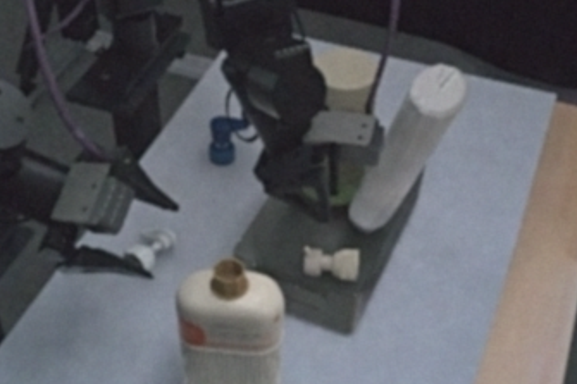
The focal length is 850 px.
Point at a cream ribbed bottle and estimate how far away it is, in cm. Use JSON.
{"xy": [221, 309], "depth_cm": 75.7}
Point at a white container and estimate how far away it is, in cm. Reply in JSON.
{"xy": [428, 104], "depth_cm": 87.5}
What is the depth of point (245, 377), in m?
0.829
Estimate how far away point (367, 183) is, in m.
0.966
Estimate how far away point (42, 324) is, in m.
0.967
